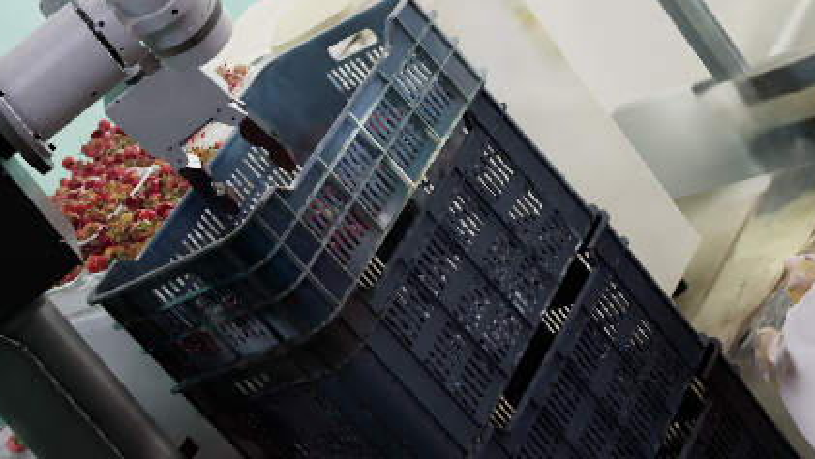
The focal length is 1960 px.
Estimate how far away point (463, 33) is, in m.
3.642
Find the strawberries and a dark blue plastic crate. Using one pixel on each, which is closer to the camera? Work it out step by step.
Strawberries: pixel (122, 183), depth ≈ 333.8 cm
Dark blue plastic crate: pixel (254, 270), depth ≈ 260.8 cm
Depths: 260.8 < 333.8
Answer: dark blue plastic crate
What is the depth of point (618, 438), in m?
3.057
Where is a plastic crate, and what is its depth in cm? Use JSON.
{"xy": [399, 415], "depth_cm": 268.6}
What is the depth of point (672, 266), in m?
3.852
